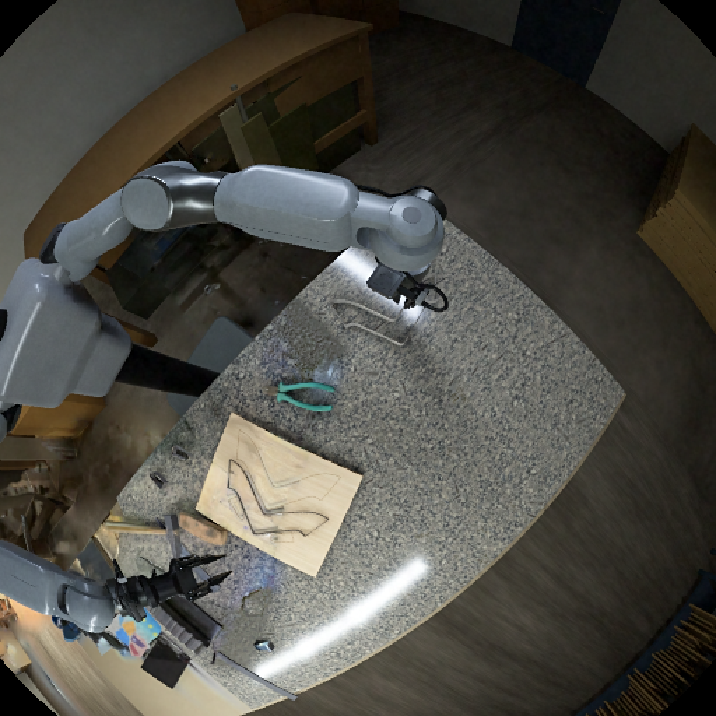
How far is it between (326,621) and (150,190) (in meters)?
0.906

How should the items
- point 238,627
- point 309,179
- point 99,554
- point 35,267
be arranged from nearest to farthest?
point 309,179 → point 35,267 → point 238,627 → point 99,554

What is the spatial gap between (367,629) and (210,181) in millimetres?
926

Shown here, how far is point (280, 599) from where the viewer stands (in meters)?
0.607

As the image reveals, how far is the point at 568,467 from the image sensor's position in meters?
0.602

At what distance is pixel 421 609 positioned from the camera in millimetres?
573

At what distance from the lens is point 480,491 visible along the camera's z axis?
0.618 metres

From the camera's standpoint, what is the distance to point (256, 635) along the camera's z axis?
0.587 m

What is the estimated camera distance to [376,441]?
2.176ft

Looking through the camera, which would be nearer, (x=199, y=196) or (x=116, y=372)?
(x=199, y=196)

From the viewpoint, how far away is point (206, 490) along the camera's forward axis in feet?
2.168

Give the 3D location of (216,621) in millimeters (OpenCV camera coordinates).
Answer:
(-379, 705, 598)

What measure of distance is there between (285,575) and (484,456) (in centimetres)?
52.9

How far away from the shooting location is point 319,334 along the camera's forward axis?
722 millimetres

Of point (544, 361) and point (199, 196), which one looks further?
point (544, 361)

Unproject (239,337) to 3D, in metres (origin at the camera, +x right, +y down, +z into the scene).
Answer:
(-0.582, -0.100, 1.512)

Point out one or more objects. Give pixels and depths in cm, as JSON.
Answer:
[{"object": "green handled pliers", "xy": [270, 390], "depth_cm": 69.2}, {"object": "black rectangular slab", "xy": [167, 655], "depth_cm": 57.9}, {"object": "brown block", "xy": [197, 525], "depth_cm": 63.0}, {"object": "hammer", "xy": [137, 529], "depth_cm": 64.4}, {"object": "light wooden board", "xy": [285, 471], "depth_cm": 65.3}]

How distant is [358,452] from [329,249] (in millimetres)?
430
